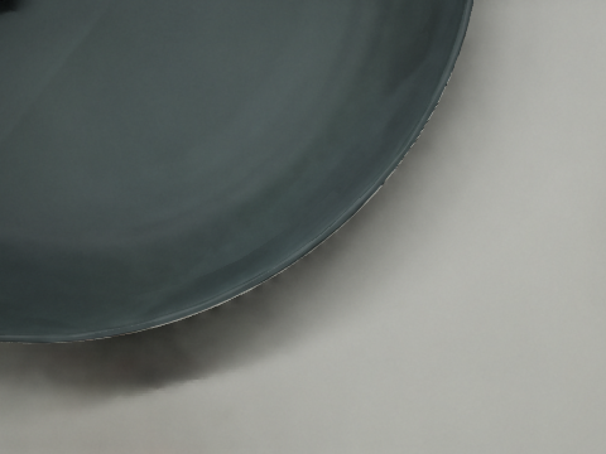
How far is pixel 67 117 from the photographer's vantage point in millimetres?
270

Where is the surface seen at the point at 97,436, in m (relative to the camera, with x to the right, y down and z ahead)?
(-0.064, 0.065, 0.254)

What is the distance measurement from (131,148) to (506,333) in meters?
0.13

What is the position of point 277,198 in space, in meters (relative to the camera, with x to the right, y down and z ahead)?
(-0.008, -0.009, 0.258)

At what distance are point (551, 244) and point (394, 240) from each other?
4.9cm

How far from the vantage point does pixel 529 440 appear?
24.4 centimetres

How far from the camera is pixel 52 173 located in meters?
0.27

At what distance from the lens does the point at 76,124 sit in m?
0.27

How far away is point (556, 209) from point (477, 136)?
3.4cm

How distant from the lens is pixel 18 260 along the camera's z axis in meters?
0.26

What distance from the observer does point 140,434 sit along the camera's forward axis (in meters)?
0.25

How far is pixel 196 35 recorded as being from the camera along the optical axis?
27.2cm

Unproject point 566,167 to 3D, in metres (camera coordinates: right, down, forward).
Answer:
(0.085, -0.019, 0.259)

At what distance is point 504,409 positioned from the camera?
0.808ft

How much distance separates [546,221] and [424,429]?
0.08m

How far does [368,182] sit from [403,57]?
0.05 meters

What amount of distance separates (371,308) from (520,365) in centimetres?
4.9

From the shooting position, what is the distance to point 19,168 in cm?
26.9
